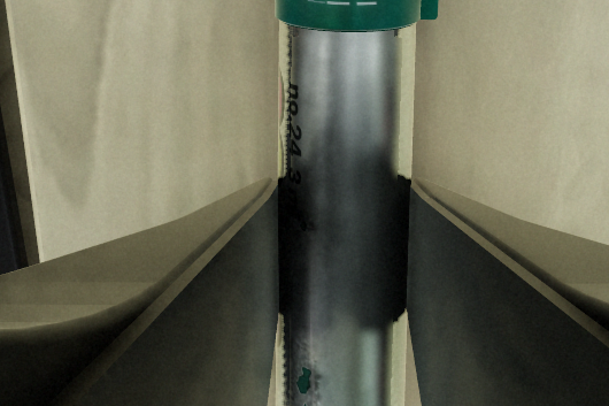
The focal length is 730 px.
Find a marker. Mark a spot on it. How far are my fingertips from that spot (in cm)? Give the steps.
Where the fingertips would meet: pixel (335, 202), depth ≈ 10.7 cm
Marker: pixel (353, 361), depth ≈ 9.6 cm
Ahead = object depth − fingertip depth = 9.6 − 10.7 = -1.1 cm
Right of the fingertips ≈ 0.2 cm
Down from the fingertips ≈ 1.9 cm
Straight-line distance = √(ahead² + right² + down²) = √((-1.1)² + 0.2² + 1.9²) = 2.2 cm
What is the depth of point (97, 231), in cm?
12.4
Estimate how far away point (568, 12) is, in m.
0.11
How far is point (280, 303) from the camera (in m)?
0.10
